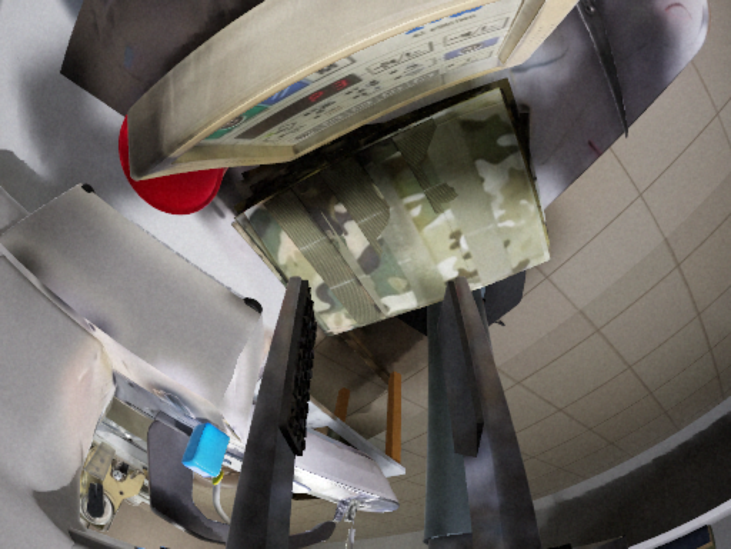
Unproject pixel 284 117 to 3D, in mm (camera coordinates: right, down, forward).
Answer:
(-34, -65, 133)

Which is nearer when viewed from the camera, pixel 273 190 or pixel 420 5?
pixel 420 5

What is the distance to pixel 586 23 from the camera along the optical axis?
0.148 meters

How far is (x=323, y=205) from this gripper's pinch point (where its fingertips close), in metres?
0.124

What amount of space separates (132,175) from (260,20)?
2.59 inches

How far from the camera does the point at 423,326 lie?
1.236 meters

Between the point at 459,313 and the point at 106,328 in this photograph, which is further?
the point at 106,328

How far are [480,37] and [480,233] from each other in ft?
0.447

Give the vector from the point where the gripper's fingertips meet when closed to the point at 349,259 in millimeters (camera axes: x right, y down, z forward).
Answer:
(-16, -21, 131)

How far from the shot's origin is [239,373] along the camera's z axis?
281 mm

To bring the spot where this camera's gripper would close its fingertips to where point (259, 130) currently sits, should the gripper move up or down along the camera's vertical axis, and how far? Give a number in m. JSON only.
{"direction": "up", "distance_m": 0.071}

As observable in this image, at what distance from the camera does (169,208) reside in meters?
0.197

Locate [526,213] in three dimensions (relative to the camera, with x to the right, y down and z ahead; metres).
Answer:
(0.108, -0.041, 0.215)

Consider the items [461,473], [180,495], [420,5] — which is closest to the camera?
[420,5]

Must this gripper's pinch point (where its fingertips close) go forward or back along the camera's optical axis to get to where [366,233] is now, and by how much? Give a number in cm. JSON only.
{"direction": "forward", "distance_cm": 11.7}

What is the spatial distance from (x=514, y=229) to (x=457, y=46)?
13.9 centimetres

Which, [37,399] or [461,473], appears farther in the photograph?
[461,473]

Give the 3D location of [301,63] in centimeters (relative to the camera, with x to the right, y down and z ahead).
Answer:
(-1.6, -5.1, 7.4)

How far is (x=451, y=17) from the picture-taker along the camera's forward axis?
0.082 meters

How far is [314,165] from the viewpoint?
0.723 feet

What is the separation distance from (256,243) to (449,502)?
0.556 meters

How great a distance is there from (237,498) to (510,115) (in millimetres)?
218

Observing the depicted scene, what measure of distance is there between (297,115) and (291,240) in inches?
4.69

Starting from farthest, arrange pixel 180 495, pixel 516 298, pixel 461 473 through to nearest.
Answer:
pixel 516 298 > pixel 461 473 > pixel 180 495

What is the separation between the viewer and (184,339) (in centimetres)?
25.4

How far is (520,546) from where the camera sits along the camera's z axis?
51mm

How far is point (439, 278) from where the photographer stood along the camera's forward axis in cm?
25.1
